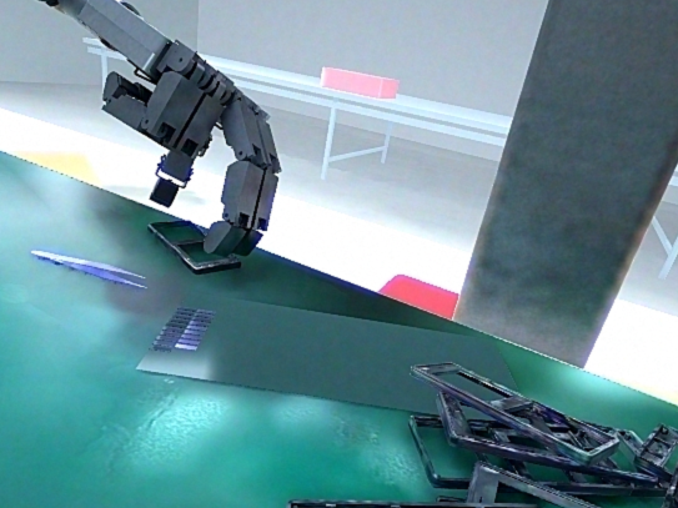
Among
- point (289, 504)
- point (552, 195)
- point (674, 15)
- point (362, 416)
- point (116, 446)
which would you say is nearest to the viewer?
point (289, 504)

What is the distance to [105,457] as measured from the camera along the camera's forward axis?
0.246 meters

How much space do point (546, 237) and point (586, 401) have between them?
0.518ft

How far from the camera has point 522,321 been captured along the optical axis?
487 mm

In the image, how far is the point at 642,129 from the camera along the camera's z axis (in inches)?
15.68

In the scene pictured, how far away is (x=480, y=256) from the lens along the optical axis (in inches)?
19.30

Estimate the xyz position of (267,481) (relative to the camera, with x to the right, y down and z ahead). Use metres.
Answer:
(-0.038, 0.123, 0.249)

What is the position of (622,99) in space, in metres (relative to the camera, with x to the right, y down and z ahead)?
(0.238, -0.129, 0.399)

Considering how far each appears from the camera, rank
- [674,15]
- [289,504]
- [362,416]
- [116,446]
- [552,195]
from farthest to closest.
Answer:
[552,195], [674,15], [362,416], [116,446], [289,504]

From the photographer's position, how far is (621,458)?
1.027 feet

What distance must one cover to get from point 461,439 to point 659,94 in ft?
1.069

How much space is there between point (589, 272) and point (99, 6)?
20.02 inches

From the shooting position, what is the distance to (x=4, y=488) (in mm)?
221

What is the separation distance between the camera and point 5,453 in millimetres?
238

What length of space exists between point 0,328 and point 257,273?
218 millimetres

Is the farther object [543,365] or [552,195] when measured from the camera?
[552,195]

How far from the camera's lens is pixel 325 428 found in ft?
0.960

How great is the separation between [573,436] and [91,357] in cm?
32.9

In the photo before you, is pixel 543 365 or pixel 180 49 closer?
pixel 180 49

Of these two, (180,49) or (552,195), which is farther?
(552,195)

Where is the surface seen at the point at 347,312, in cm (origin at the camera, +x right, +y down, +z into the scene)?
(0.8, 5.5, 43.5)

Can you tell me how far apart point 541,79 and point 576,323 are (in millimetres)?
234

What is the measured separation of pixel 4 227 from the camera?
47.8cm
